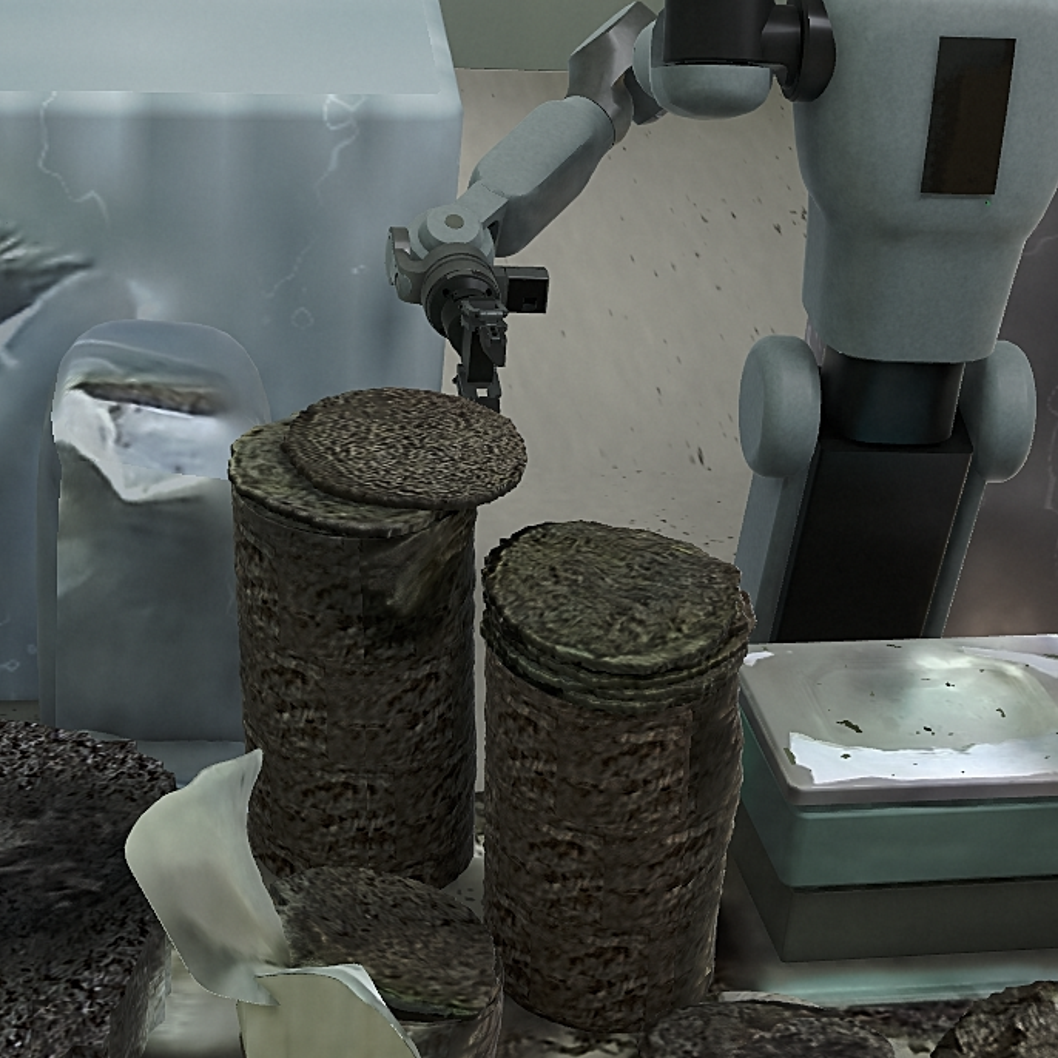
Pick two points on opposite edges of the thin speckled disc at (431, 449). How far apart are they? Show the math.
Real span: about 20.9 cm
Opposite edges: (284, 440), (527, 456)
Span in the image = sqrt((527 - 284)^2 + (456 - 440)^2) = 244 px
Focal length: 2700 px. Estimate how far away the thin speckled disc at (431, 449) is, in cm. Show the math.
Depth = focal length * real span / span in the image = 2700 * 20.9 / 244 = 231.3 cm
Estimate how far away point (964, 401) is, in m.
2.715
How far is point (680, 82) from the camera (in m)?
2.483
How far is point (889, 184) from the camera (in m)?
2.492
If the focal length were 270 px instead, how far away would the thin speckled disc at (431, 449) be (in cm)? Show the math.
Depth = focal length * real span / span in the image = 270 * 20.9 / 244 = 23.1 cm
